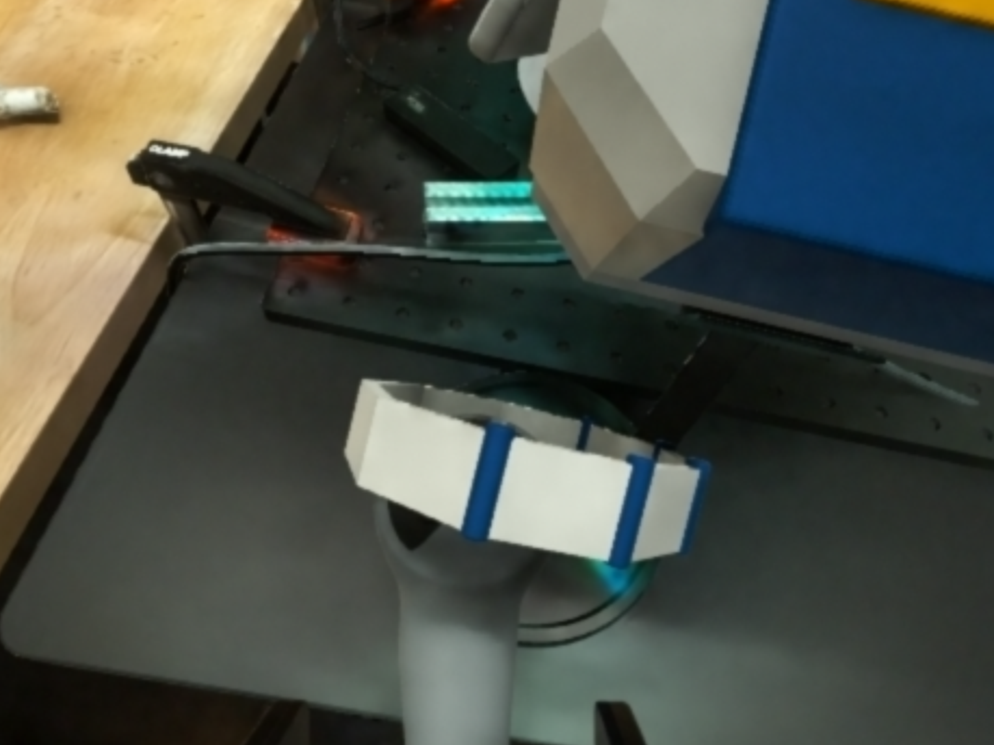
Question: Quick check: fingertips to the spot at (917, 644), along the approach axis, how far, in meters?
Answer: 0.113 meters

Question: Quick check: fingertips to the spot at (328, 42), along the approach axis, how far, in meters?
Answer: 0.262 meters

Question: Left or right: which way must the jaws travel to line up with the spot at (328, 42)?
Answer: Left

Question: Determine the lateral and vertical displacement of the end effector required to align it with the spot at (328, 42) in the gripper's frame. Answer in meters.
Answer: 0.099 meters to the left / 0.289 meters up

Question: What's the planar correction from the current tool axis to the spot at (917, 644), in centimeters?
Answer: 17.8 centimeters to the right / 3.1 centimeters down

